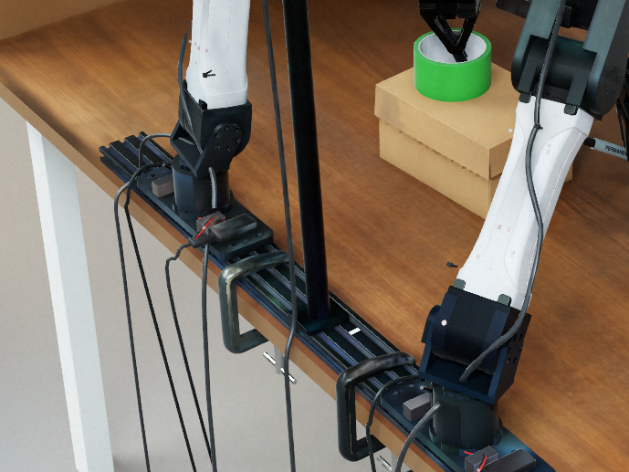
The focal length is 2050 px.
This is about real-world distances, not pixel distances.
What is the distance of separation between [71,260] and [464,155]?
0.791 metres

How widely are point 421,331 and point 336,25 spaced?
0.693m

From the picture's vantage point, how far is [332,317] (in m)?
2.141

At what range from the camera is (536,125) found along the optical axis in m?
1.897

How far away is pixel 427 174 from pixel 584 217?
0.193 meters

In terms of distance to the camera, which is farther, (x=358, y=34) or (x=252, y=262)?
(x=358, y=34)

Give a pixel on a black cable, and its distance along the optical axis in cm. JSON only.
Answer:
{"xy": [270, 50], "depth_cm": 197.4}

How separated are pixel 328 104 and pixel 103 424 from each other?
0.759 m

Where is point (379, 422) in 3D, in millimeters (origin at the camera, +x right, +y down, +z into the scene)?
(65, 185, 2041)

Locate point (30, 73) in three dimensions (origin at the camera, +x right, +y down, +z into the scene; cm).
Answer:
(-36.9, -21.1, 265.8)

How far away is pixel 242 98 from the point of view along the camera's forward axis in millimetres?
2231

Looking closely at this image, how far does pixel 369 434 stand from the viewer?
6.671 ft

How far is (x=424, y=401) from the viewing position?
6.515 ft

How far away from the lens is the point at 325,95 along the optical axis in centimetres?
257.7

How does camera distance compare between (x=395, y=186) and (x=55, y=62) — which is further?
(x=55, y=62)

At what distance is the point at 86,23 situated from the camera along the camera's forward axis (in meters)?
2.766

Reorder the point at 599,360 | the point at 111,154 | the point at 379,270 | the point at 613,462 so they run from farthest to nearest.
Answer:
the point at 111,154 → the point at 379,270 → the point at 599,360 → the point at 613,462

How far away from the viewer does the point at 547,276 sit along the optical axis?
223.1 centimetres
